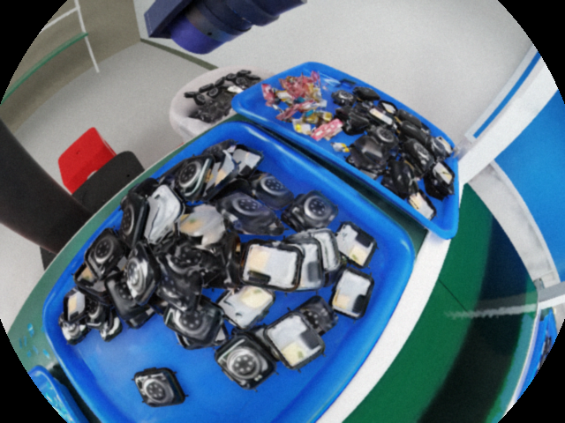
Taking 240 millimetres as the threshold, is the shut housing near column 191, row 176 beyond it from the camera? No.
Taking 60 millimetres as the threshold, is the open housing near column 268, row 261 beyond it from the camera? Yes.
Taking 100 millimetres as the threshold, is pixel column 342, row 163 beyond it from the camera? Yes.
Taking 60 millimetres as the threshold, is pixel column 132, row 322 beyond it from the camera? Yes.
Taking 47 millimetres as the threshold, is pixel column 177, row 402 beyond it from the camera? Yes.
